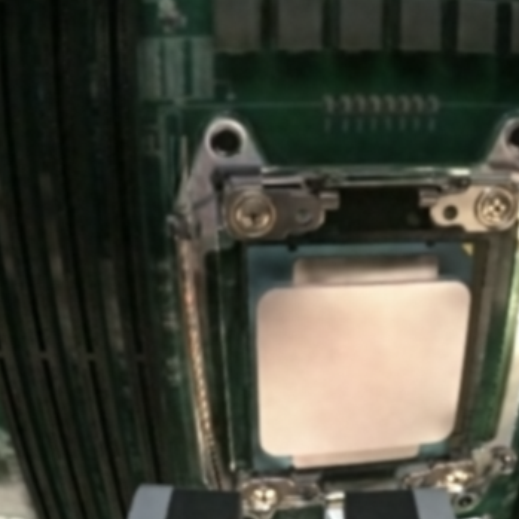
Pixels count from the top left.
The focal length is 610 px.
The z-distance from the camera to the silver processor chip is 11 cm.
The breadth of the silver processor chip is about 4 cm.
